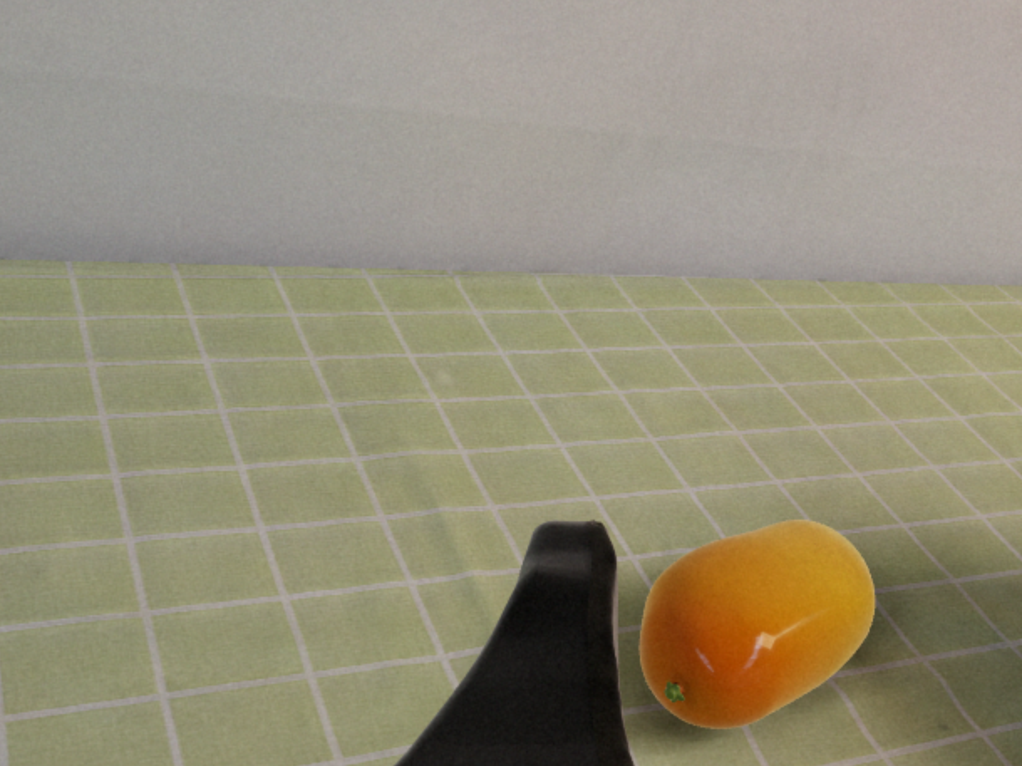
- How wide is the orange mango at (731, 619), for grasping purposes? Use a full sentence.
- From the image, the width of the orange mango at (731, 619) is estimated at 6.2 cm.
